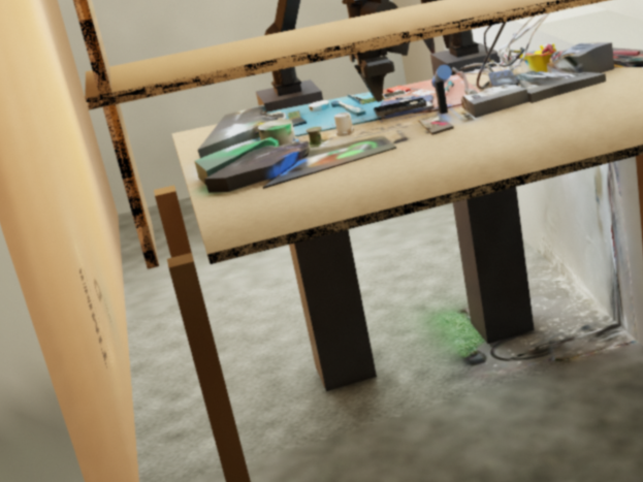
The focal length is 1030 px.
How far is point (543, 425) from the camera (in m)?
2.45
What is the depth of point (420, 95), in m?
2.28
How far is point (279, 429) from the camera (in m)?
2.59
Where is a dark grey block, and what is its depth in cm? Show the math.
Position in the image: (597, 52)
Edges: (550, 57), (612, 57)
Span in pixels = 612 - 550 = 62 px
True span ≈ 13.8 cm
Distance = focal length · true span / span in pixels = 1030 · 13.8 / 62 = 229.3 cm
